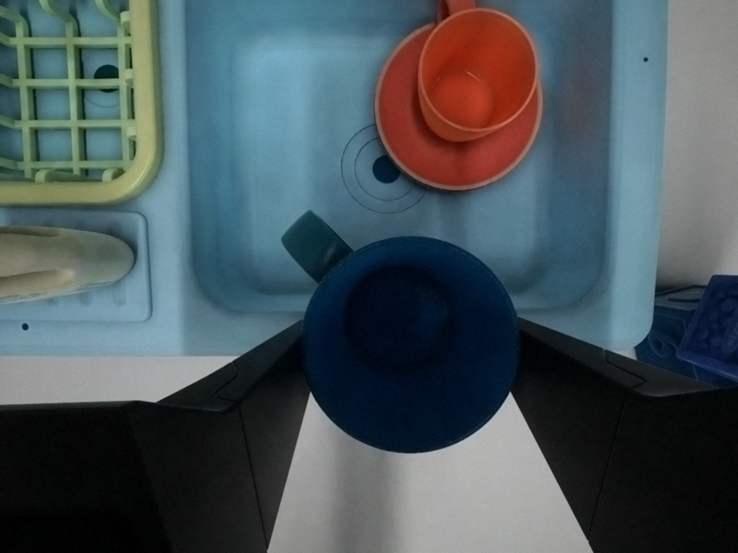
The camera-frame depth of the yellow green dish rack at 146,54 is 151 mm.
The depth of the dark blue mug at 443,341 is 129 mm.
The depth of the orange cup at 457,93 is 205 mm.
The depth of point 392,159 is 206 mm.
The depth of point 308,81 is 215 mm.
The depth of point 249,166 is 216 mm.
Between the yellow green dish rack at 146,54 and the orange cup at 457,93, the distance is 160 mm.
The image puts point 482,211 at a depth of 218 mm.
